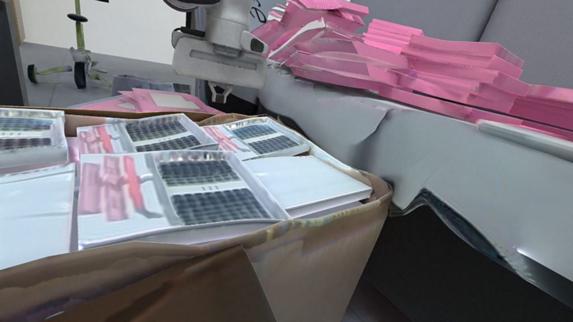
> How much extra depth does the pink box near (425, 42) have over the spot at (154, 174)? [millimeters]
243 mm.
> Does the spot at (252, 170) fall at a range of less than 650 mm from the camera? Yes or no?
Yes.
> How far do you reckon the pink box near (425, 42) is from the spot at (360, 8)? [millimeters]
327 mm.
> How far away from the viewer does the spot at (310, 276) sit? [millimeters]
292 mm.
